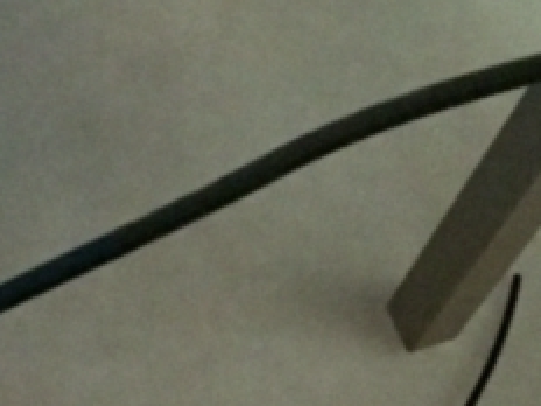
Q: Say how much deeper the point at 488,38 sits than the point at 523,157.
A: Approximately 1.2 feet.
Q: Quick one: depth of the point at 108,185?
A: Approximately 3.9 feet.
Q: Where along the depth axis is the point at 418,190, counting from the camera?
A: Approximately 4.1 feet.
Q: Estimate the camera's range to the point at 71,54.
A: Approximately 4.1 feet.
Q: I'm wondering how far the point at 523,157 is from the point at 218,295.
A: Approximately 0.9 feet.
